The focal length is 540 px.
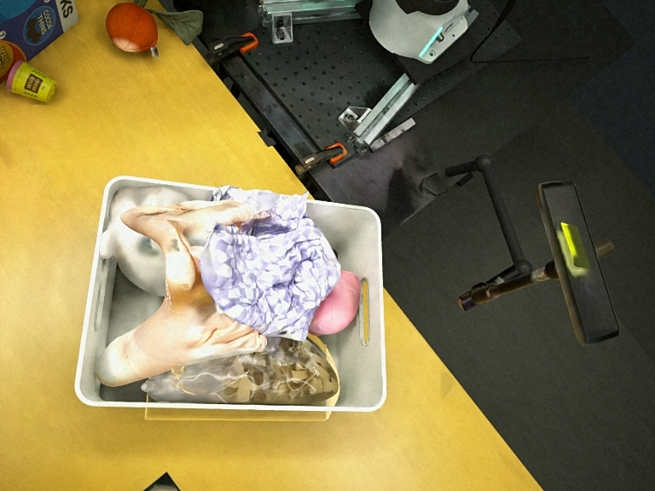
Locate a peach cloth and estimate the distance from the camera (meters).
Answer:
(196, 315), 0.626 meters

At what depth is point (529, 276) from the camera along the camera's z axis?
25.54 inches

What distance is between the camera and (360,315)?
815mm

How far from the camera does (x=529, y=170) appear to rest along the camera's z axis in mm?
2127

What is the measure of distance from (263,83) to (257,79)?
0.57 inches

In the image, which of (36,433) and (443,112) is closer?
(36,433)

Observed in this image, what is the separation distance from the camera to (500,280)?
83.0cm

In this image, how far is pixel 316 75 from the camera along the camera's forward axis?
1.032 meters

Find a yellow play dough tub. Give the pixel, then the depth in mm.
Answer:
[23,83], 828 mm

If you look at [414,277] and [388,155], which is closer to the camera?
[388,155]

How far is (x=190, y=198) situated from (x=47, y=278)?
0.816 ft

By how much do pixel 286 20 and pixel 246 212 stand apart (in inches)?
20.10

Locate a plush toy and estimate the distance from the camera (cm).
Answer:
[136, 35], 89.3 cm

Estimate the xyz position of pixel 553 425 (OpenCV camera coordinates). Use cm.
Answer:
(75.6, 60.4, 180.1)

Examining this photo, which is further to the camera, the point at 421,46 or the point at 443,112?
the point at 443,112

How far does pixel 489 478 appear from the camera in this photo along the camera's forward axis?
2.943ft

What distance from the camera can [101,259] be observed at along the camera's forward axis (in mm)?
689

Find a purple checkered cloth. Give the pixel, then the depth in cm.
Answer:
[252, 278], 68.2 cm

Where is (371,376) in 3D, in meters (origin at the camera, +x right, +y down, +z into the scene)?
(0.062, 0.184, 0.755)

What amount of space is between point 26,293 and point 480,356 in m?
1.428

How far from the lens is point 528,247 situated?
6.580ft
